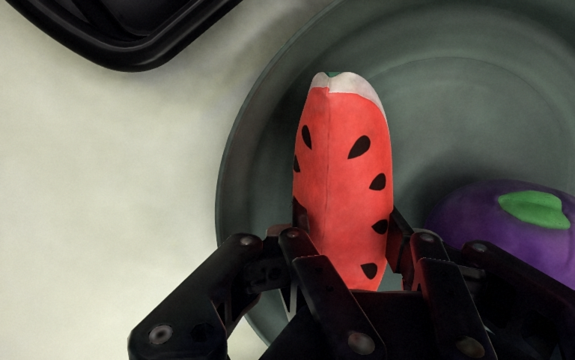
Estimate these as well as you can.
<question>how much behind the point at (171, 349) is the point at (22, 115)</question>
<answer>10.7 centimeters, approximately.</answer>
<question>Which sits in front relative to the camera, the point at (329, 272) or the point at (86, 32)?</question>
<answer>It looks like the point at (329, 272) is nearer.</answer>
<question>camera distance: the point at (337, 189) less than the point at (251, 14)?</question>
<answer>yes</answer>
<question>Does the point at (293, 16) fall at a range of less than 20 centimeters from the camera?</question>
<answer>yes</answer>
